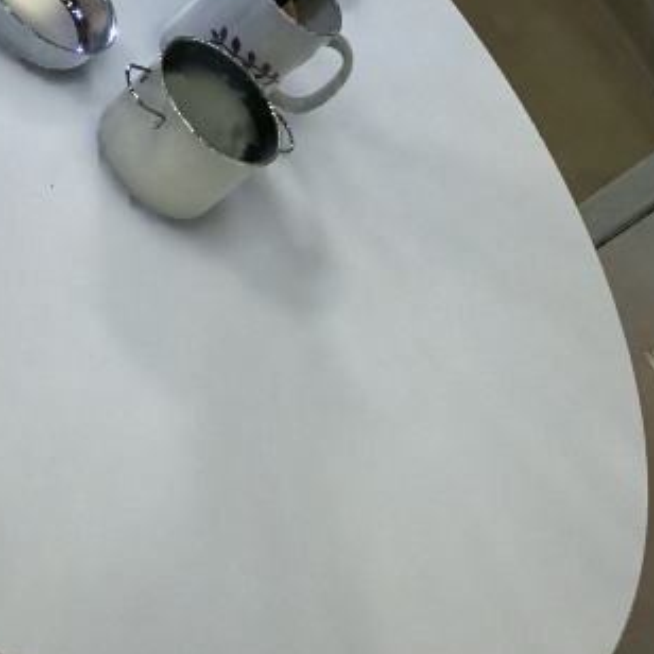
The picture puts the small steel pan at column 49, row 13 at a depth of 94.9 cm.
The picture puts the steel pot at column 173, row 136 at a depth of 88.2 cm.
The picture puts point column 202, row 419 at a depth of 85.9 cm.
The picture puts point column 302, row 122 at a depth of 110.1 cm.
The picture puts point column 173, row 126 at a depth of 87.9 cm.
The picture puts point column 336, row 156 at a depth of 111.1 cm.
Of the pair point column 559, row 345 and point column 141, row 243, the one farther out is point column 559, row 345.
